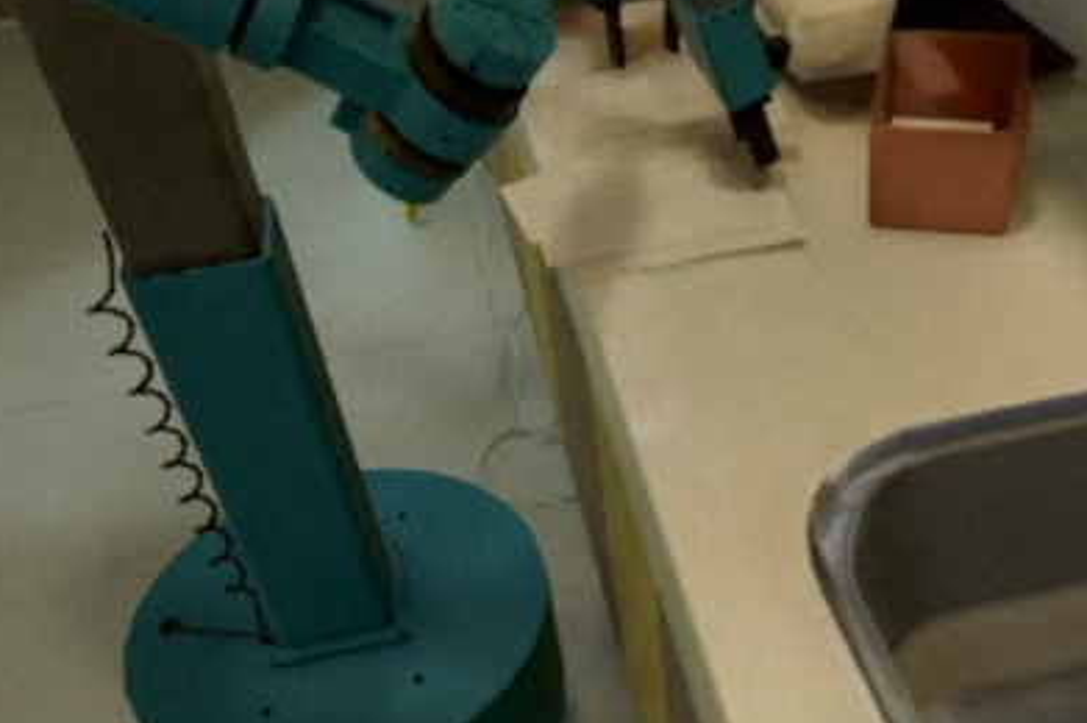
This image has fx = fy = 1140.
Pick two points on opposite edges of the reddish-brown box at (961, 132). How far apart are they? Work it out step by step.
True size ≈ 12.6 cm
Endpoints: (870, 128), (1028, 136)
Apparent size = √((1028 - 870)² + (136 - 128)²) = 158 px
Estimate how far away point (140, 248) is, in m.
1.071
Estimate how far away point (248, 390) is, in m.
1.190
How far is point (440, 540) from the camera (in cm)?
160.8
